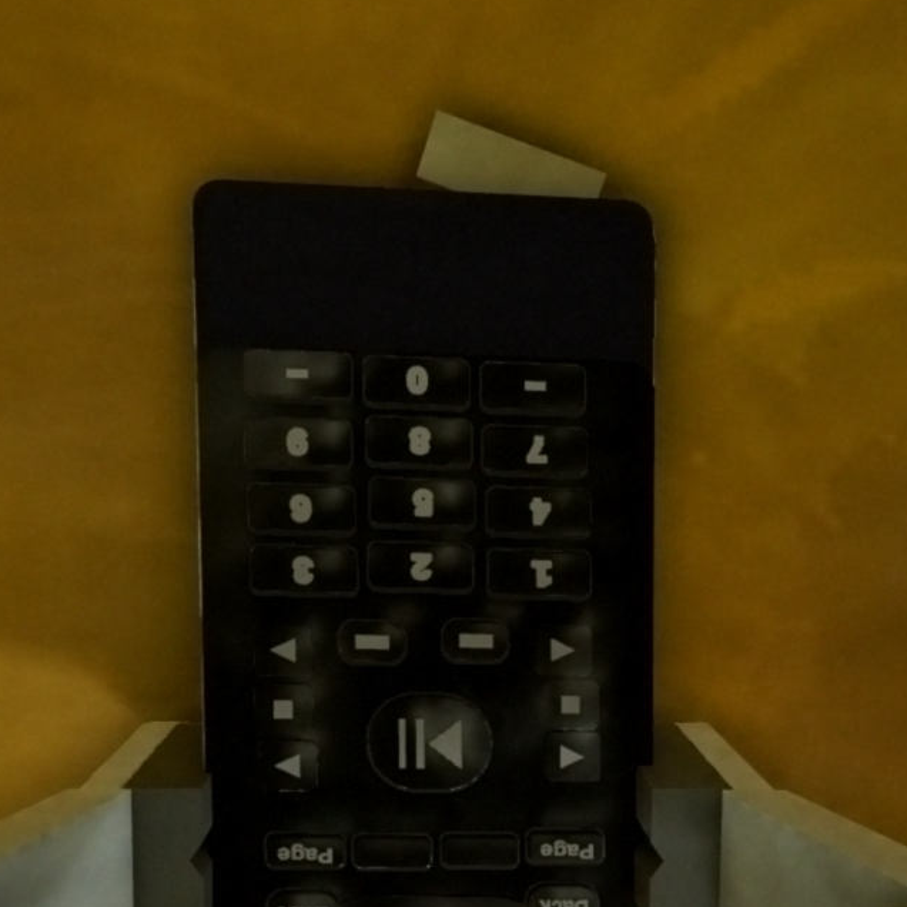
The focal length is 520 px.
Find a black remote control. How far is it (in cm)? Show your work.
Position in the image: (415, 575)
Edges: (200, 556), (654, 556)
Apparent span = 654 - 200 = 454 px
Actual span ≈ 5.6 cm
Distance = focal length × actual span / apparent span = 520 × 5.6 / 454 = 6.4 cm
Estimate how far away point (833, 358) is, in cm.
7.2
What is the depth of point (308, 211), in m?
0.06
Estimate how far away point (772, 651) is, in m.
0.09
